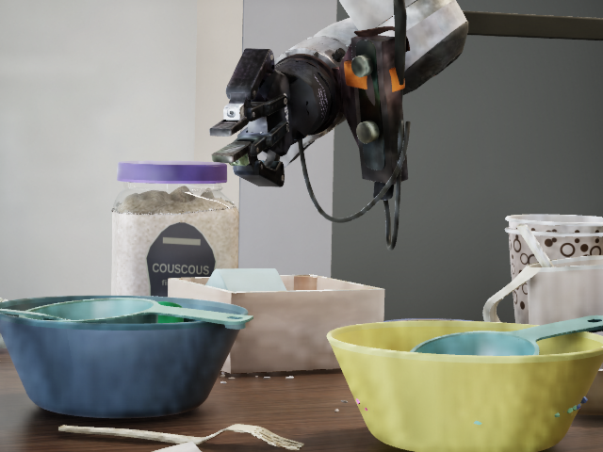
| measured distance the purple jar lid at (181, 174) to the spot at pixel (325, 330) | 0.22 meters |
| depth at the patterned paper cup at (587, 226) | 1.53 meters |
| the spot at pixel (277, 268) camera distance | 3.33 meters |
